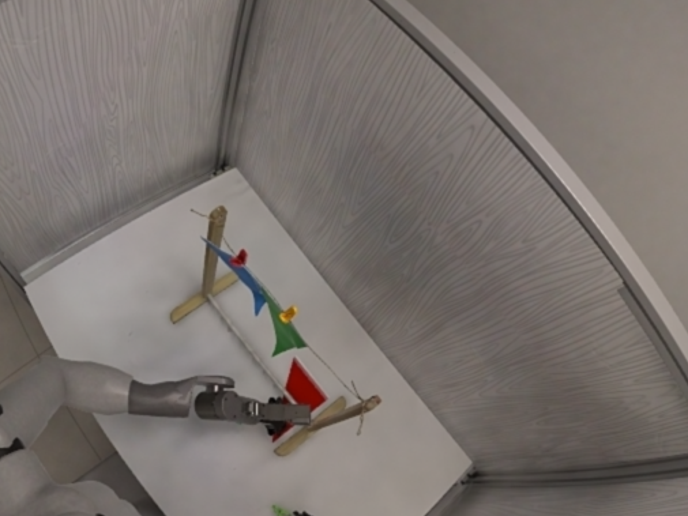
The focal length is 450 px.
### please estimate depth for the blue triangle flag seen at <249, 282>
In centimeters, please. Format: JSON
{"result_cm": 79.4}

### Need to know if the wooden stand seen at <211, 290> is further from the camera than the surface at <45, 400>. Format: JSON
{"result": true}

### Which of these two is further from the camera: the red triangle flag seen at <301, 388>, the green triangle flag seen at <290, 338>? Format: JSON
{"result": "red triangle flag"}

### the depth at the surface at <438, 489>? In centimeters, please. Format: JSON
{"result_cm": 106.2}

### Does the surface at <544, 174> appear closer to the camera than the surface at <240, 469> in this picture? Format: JSON
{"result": true}

### distance camera the surface at <307, 470>
In centimeters, please. Format: JSON
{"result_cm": 99.3}

### distance camera the surface at <275, 110>
In centimeters, please. Format: JSON
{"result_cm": 99.1}

